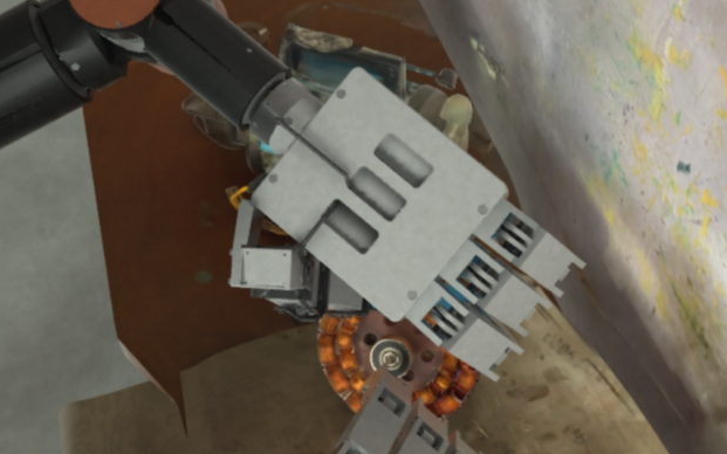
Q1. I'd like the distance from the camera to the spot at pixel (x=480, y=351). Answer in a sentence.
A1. The depth is 62.4 cm.

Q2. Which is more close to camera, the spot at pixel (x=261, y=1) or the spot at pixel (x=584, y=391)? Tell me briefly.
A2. Closer: the spot at pixel (x=584, y=391)

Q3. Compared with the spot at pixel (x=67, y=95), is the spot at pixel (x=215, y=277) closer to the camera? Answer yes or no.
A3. no

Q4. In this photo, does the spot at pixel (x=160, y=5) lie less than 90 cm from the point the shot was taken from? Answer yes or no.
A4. yes

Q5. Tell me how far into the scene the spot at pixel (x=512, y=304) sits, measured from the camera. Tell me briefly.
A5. Looks like 62.2 cm.

